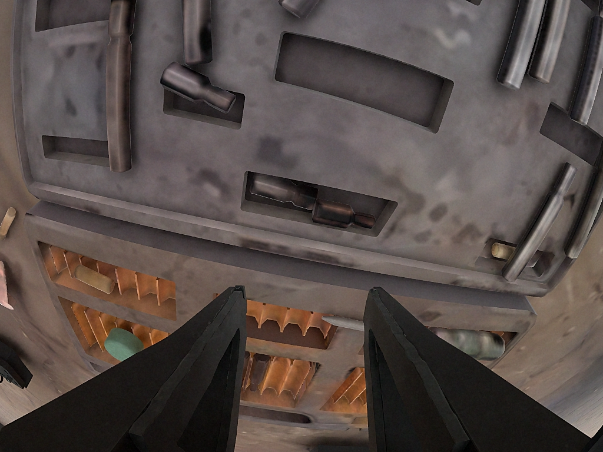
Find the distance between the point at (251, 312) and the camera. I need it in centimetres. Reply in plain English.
17.3 centimeters, roughly.
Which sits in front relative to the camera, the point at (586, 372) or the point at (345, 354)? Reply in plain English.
The point at (345, 354) is nearer the lens.
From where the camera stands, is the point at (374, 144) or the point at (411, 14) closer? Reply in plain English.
Pretty sure it's the point at (411, 14).
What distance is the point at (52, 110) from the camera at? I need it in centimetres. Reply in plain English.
Close to 10.4 centimeters.
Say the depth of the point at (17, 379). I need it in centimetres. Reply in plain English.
The camera is 25.4 centimeters from the point at (17, 379).
